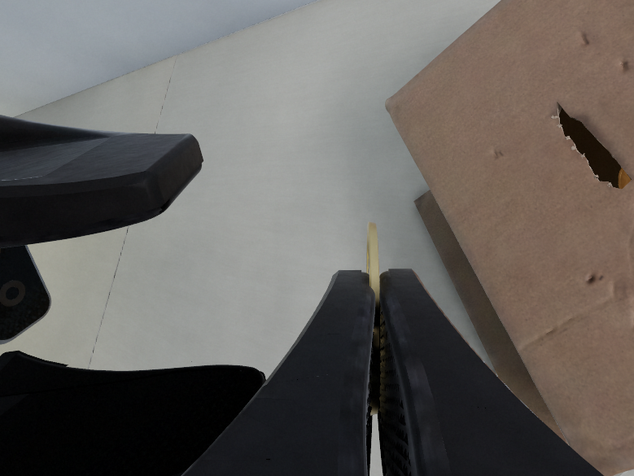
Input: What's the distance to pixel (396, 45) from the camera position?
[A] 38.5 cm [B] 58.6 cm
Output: A
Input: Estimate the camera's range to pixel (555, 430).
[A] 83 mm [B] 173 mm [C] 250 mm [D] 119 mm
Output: C
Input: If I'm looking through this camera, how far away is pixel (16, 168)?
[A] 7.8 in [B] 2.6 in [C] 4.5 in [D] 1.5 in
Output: B
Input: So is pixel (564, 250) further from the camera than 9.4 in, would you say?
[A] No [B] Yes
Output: A
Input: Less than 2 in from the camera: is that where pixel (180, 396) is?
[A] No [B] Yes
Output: A
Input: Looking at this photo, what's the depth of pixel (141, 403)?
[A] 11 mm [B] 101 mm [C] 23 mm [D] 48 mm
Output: B
